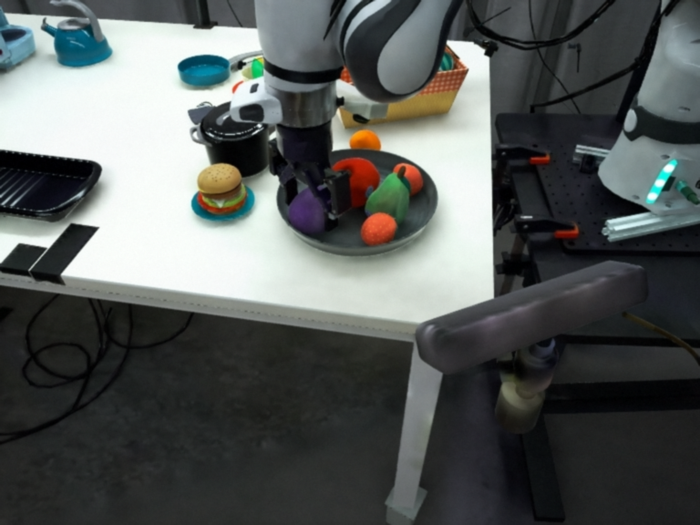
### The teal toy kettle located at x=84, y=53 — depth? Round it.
~122 cm

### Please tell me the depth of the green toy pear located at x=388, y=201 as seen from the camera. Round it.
~77 cm

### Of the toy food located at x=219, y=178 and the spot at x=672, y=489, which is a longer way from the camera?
the spot at x=672, y=489

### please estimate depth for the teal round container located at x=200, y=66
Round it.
~122 cm

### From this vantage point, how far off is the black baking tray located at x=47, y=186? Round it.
~90 cm

